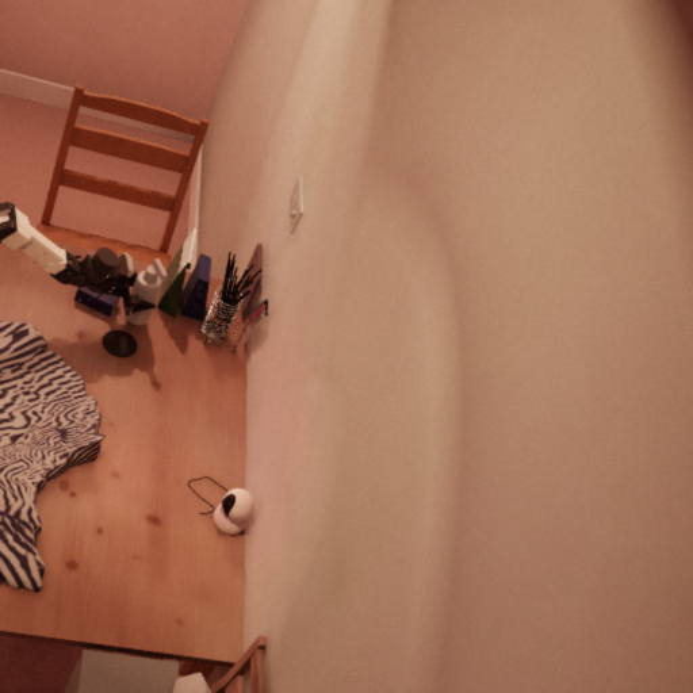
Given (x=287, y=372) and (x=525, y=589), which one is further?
(x=287, y=372)

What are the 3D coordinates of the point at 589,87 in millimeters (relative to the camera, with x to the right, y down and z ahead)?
(341, -364, 1766)

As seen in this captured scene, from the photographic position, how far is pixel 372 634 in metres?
2.117

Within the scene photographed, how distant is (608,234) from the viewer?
162.2cm

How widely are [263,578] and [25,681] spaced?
3.187ft

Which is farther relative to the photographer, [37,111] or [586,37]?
[37,111]

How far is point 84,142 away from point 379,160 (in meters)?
1.450

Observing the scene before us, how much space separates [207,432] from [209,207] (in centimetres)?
150.7

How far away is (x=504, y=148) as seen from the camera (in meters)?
2.016

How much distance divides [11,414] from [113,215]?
1798 millimetres

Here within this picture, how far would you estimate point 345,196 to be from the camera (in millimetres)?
2844

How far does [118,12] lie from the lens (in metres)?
4.694

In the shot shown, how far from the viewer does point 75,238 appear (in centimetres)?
393.3

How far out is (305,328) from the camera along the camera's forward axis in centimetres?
294.0

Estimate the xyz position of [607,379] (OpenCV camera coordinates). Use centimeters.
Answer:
(32.0, 4.1, 154.6)

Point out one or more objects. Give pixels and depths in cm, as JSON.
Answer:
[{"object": "coaster", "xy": [117, 343], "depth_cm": 330.7}, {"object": "pale pump bottle", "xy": [142, 287], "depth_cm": 323.9}, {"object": "chair", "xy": [114, 106], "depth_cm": 371.8}]

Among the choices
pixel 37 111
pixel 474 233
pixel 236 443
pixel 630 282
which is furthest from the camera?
pixel 37 111

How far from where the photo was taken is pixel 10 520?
9.268ft
